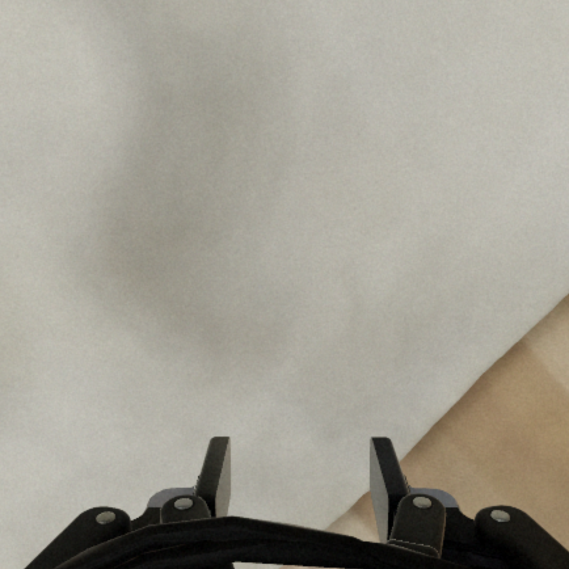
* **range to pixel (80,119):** 18.2 cm
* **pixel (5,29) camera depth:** 17.8 cm
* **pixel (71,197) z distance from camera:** 18.2 cm
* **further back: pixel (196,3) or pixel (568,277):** pixel (568,277)
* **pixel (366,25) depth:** 21.4 cm
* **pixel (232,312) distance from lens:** 22.2 cm
